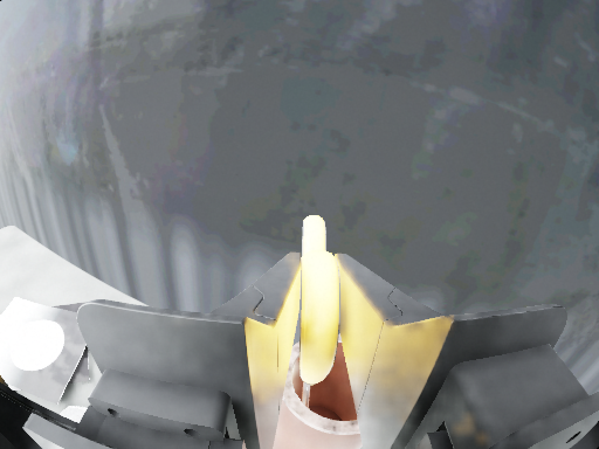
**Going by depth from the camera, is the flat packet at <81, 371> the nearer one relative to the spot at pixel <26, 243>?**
Yes

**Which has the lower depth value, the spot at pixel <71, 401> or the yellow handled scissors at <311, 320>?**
The yellow handled scissors at <311, 320>

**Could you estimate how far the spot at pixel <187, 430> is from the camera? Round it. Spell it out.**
Four centimetres

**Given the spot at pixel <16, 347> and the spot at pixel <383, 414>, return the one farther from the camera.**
The spot at pixel <16, 347>

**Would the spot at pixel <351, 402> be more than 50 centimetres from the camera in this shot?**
No

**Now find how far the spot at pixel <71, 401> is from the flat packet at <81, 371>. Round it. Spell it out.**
Four centimetres

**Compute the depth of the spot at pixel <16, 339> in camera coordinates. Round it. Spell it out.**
Twenty-two centimetres

